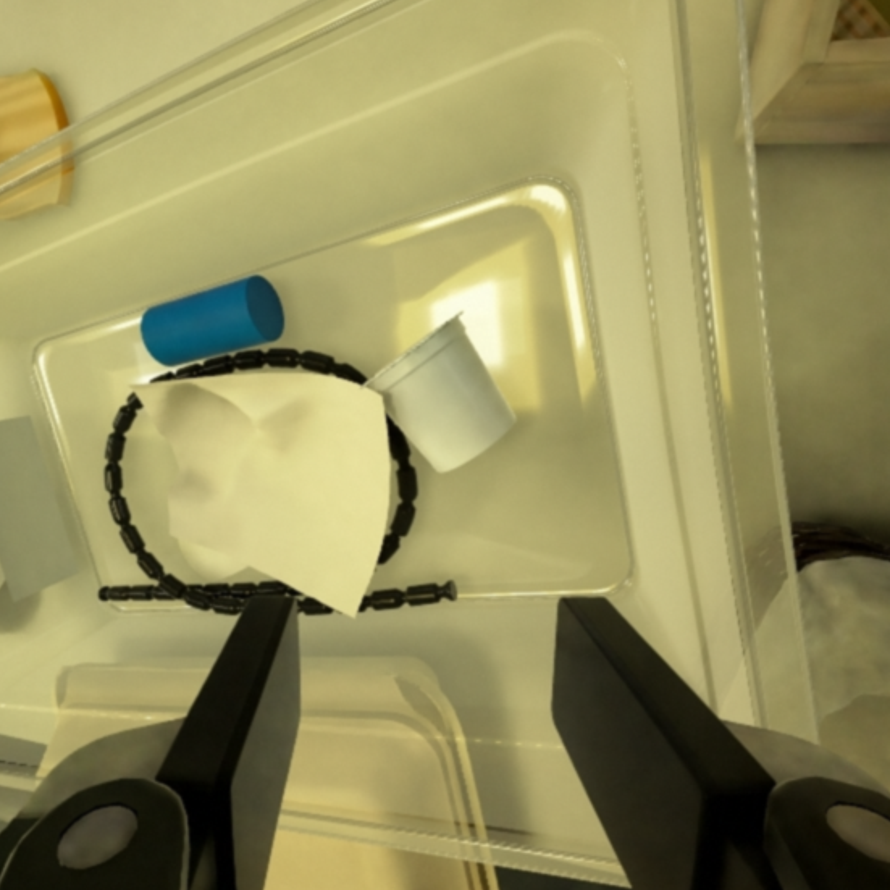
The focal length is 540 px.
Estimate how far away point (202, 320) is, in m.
0.230
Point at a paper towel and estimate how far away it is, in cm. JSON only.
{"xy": [293, 462], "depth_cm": 25.0}
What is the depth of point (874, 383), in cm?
17.9
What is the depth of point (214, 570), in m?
0.294
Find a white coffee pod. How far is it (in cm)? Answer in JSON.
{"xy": [446, 404], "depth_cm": 18.9}
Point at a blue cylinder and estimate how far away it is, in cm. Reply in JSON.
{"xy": [223, 319], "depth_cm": 22.7}
